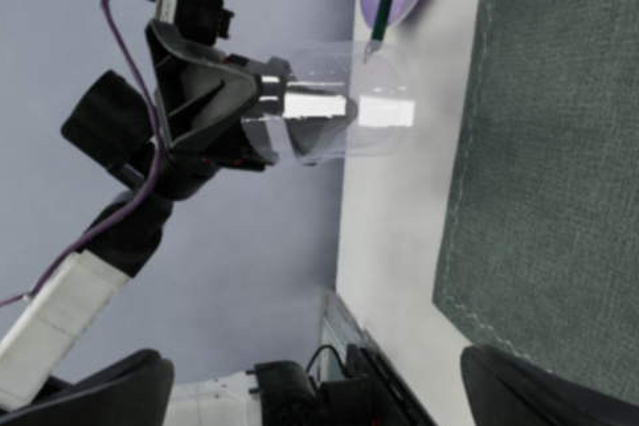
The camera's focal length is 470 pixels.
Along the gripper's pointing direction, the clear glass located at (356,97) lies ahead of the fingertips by 0.166 metres.
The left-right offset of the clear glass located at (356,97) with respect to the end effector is 0.024 metres right.
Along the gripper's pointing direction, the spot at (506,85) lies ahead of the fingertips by 0.251 metres.
